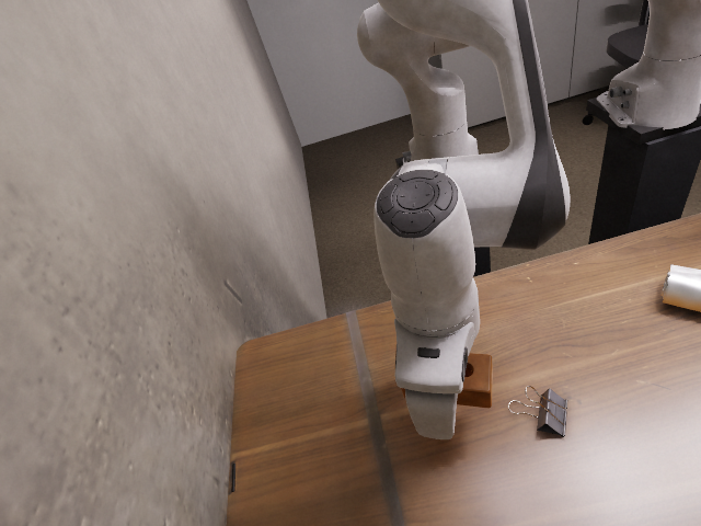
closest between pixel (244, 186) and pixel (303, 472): pixel (303, 472)
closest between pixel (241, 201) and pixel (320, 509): pixel (320, 509)
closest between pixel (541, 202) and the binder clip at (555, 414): pixel (541, 202)
